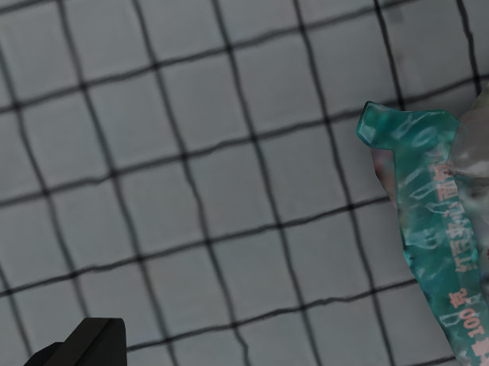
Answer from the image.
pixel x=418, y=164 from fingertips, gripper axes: 3.8 cm right, 0.3 cm up and 20.0 cm forward
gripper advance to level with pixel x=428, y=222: 19.8 cm
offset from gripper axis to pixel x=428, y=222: 4.4 cm right and 2.5 cm down
